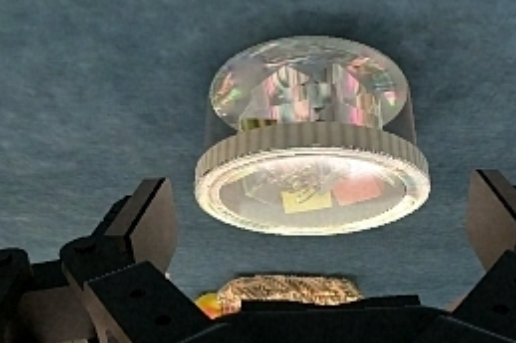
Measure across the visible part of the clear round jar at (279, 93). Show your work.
True size: about 9.1 cm
Opposite edges: (207, 95), (410, 90)
Apparent size = sqrt((410 - 207)^2 + (95 - 90)^2) = 203 px
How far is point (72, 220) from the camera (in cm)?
42.7
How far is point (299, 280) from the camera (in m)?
0.61
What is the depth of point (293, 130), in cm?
19.4
